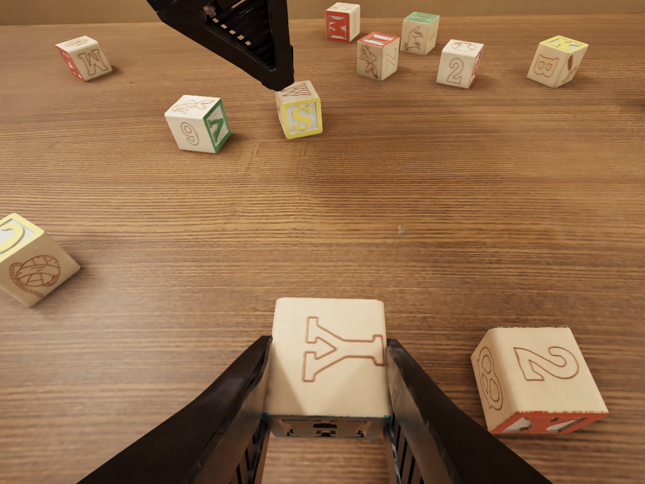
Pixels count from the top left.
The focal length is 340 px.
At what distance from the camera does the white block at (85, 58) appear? 34.9 cm.
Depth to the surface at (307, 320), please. 9.1 cm.
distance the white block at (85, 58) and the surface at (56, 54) 10.7 cm.
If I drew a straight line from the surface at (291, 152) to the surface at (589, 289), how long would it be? 20.4 cm.
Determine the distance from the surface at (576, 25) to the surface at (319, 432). 53.1 cm.
